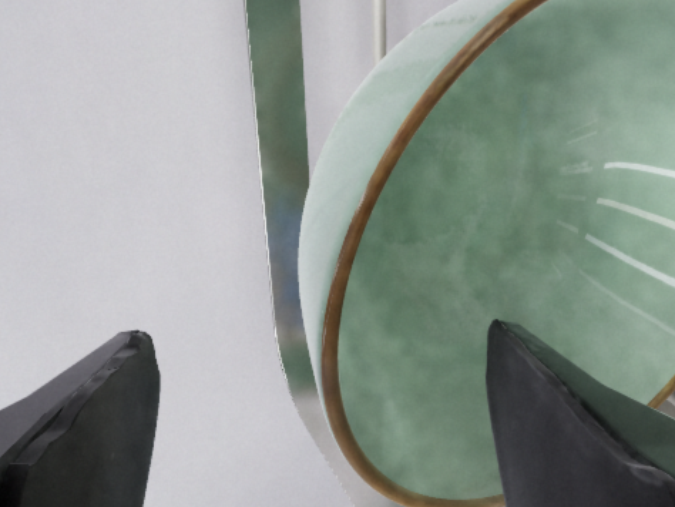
> Which is nearest the camera out of the point at (205,323) and the point at (442,298)?
the point at (442,298)
> Which is nearest the camera out of the point at (328,218) and the point at (91,194)?
the point at (328,218)
> Which is nearest the camera out of the point at (133,94) and the point at (406,54)?
the point at (406,54)
> How far into the scene is the point at (537,373), counting from the camera (inches)?
about 4.6 inches
